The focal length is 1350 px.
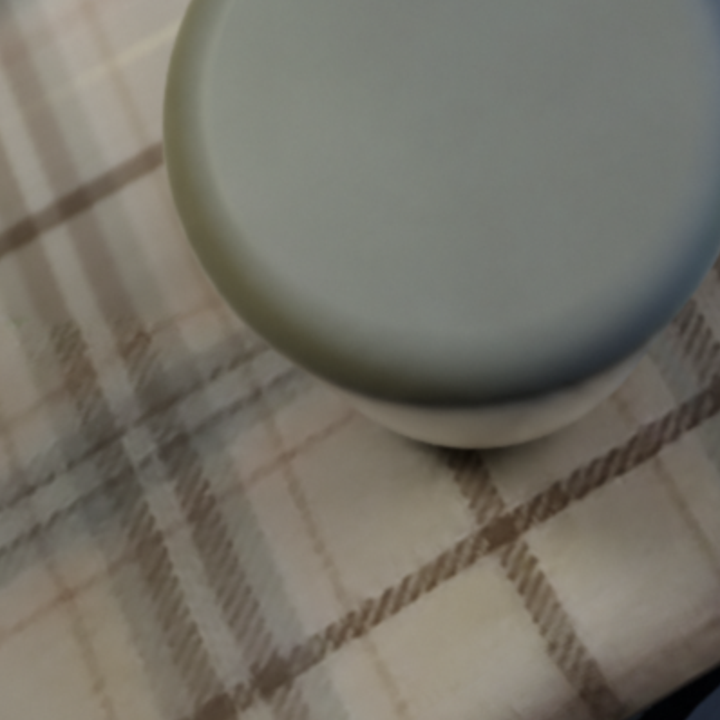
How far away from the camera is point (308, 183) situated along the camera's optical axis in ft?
0.492

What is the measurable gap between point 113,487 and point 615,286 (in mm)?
132

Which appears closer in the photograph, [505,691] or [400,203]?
[400,203]

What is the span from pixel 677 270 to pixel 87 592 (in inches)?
5.61

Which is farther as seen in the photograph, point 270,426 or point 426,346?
point 270,426

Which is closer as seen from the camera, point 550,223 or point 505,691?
point 550,223

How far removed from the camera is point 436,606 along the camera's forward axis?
0.244m

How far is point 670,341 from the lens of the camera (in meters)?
0.244

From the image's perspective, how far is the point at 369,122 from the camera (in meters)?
0.150

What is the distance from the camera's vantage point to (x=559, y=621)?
24.2cm

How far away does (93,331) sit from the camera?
0.840ft

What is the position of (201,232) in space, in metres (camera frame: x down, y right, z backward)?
(-0.014, -0.018, -0.154)

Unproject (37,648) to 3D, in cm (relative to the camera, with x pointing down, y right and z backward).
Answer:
(5.0, -5.6, -25.1)

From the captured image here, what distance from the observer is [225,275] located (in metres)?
0.154

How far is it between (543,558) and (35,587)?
0.091 m

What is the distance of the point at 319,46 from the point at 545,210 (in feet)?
0.104

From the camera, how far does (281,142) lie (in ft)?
0.495
